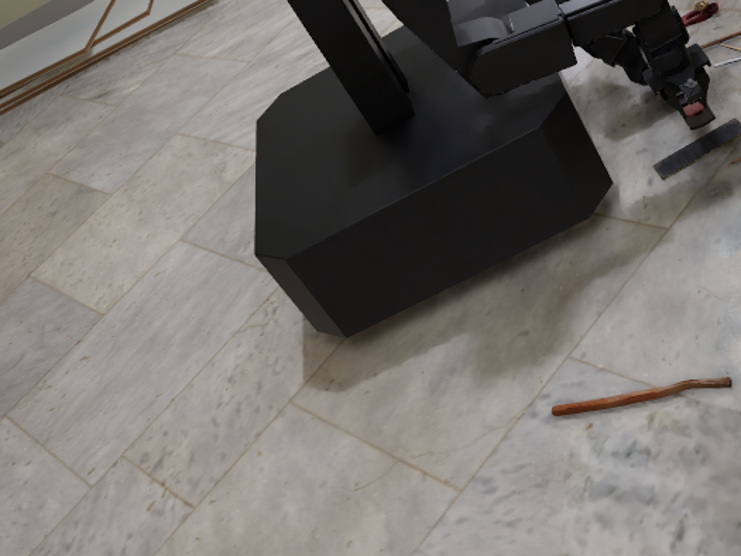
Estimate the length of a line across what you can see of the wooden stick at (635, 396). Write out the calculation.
Physical size ≈ 27.1 cm
Opposite edges: (552, 411), (732, 379)
Apparent size = √((732 - 552)² + (411 - 379)²) = 183 px
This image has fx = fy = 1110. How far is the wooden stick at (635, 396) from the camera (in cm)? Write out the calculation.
Distance from the camera = focal length × physical size / apparent size = 1110 × 27.1 / 183 = 164.4 cm
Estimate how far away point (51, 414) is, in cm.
239.7
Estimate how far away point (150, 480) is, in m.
2.06
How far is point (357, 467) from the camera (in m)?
1.81
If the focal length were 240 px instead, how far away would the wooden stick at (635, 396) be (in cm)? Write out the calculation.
Distance from the camera = focal length × physical size / apparent size = 240 × 27.1 / 183 = 35.5 cm
